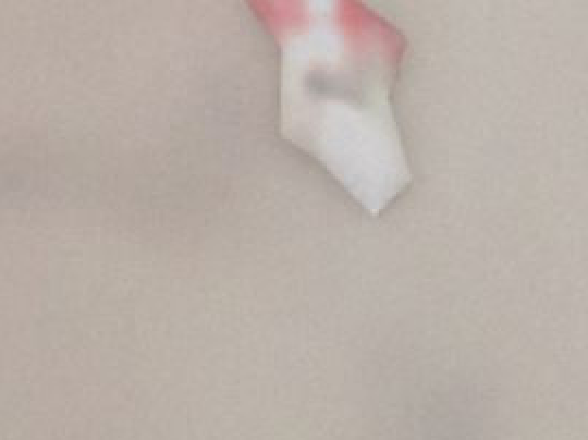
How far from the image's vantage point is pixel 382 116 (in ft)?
2.34

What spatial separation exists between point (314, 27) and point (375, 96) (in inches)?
0.80

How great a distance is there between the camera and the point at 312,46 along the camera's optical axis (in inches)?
28.32

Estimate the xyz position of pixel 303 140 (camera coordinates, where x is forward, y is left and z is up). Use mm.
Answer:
(714, -2, 17)

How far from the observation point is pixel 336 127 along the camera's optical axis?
712mm

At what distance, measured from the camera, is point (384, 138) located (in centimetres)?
71.1

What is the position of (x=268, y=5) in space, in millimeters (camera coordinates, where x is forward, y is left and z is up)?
(724, 5, 46)

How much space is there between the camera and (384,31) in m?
0.72

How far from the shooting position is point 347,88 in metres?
0.72

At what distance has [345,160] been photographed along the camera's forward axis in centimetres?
71.0

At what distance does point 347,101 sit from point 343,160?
13 millimetres

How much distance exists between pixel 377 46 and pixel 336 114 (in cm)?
1.8

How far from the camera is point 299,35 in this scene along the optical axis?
2.365ft

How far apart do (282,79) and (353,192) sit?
0.03 meters

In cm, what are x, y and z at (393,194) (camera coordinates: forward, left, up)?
(71.1, -2.1, 0.5)

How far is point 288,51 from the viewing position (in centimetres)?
72.2
